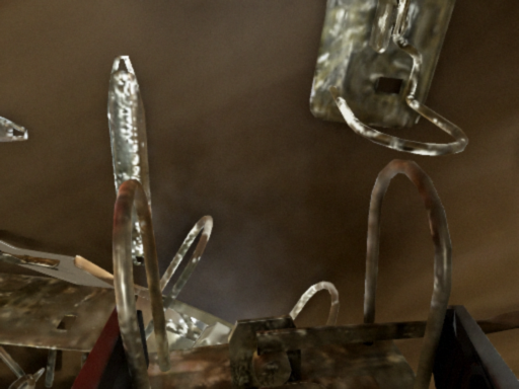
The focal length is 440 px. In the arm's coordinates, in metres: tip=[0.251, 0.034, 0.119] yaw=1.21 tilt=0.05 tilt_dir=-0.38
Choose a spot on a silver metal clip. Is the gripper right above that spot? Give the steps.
Silver metal clip: at (377, 45)
Going straight down, the gripper lands at: (274, 155)
Offset right in the image ≈ 0.042 m
Offset up in the image ≈ 0.058 m
Image right, in the arm's axes = (cos(yaw), sin(yaw)) = (cos(1.21), sin(1.21)) = (0.353, 0.936)
Image up, in the arm's axes = (-sin(yaw), cos(yaw)) = (-0.936, 0.353)
Move = offset right × image right + offset up × image up = 0.042 × (0.353, 0.936) + 0.058 × (-0.936, 0.353) = (-0.039, 0.060) m
New position = tip + move = (0.251, 0.034) + (-0.039, 0.060) = (0.212, 0.094) m
Length of the move = √((-0.039)² + 0.060²) = 0.072 m
Lined up (within 0.02 m)? 0.072 ≥ 0.02, so no
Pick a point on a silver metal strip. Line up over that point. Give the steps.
Silver metal strip: at (126, 130)
Going straight down, the gripper lands at: (274, 155)
Offset right in the image ≈ -0.074 m
Offset up in the image ≈ 0.015 m
Image right, in the arm's axes = (cos(yaw), sin(yaw)) = (cos(1.21), sin(1.21)) = (0.353, 0.936)
Image up, in the arm's axes = (-sin(yaw), cos(yaw)) = (-0.936, 0.353)
Move = offset right × image right + offset up × image up = -0.074 × (0.353, 0.936) + 0.015 × (-0.936, 0.353) = (-0.040, -0.064) m
New position = tip + move = (0.251, 0.034) + (-0.040, -0.064) = (0.211, -0.030) m
Length of the move = √((-0.040)² + (-0.064)²) = 0.075 m
Lined up to begin with (within 0.02 m)? 0.075 ≥ 0.02, so no
